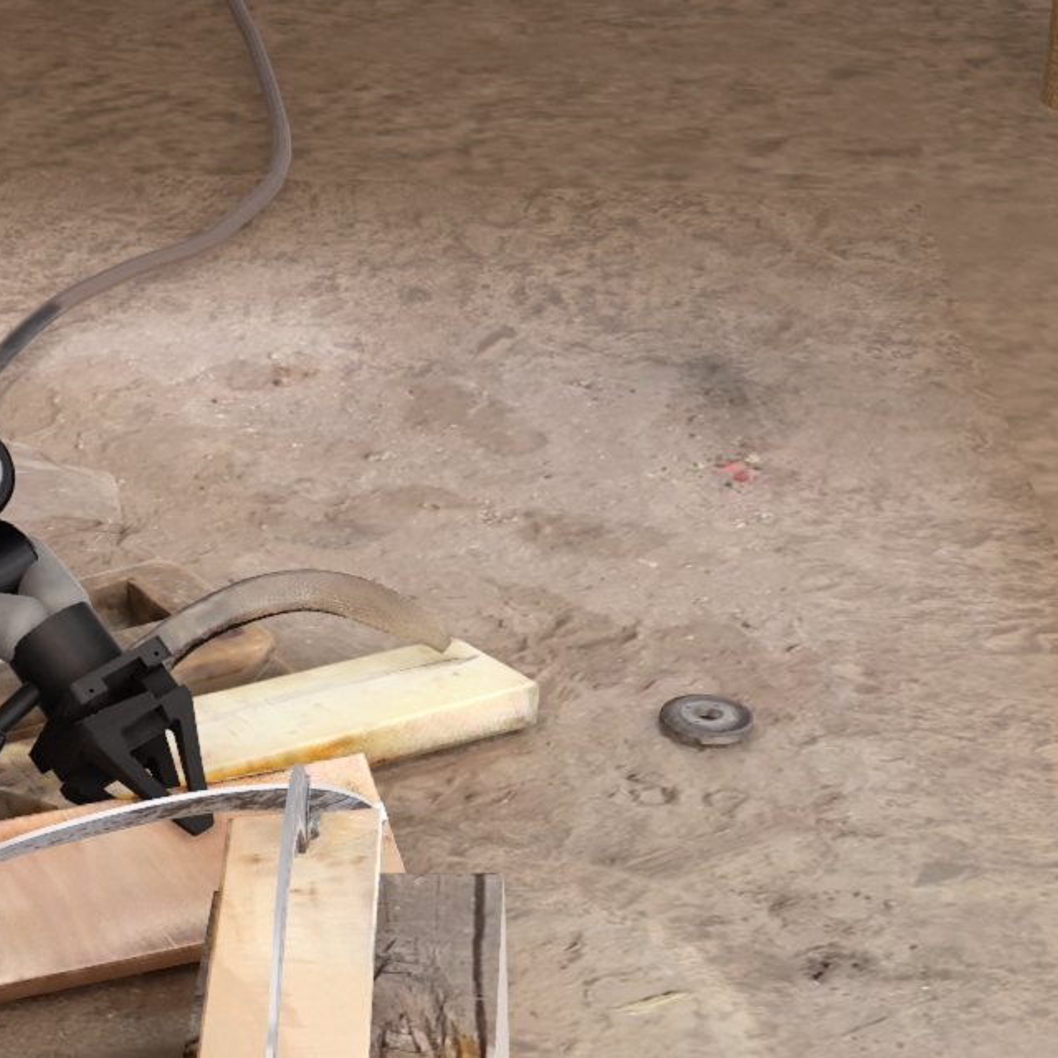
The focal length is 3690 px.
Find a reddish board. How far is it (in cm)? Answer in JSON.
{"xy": [147, 870], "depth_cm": 201.5}
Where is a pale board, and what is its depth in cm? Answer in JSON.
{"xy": [296, 919], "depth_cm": 183.2}
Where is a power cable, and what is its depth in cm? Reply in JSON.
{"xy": [248, 30], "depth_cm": 353.6}
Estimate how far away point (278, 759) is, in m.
2.20
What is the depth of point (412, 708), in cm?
224.9
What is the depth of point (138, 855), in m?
2.02
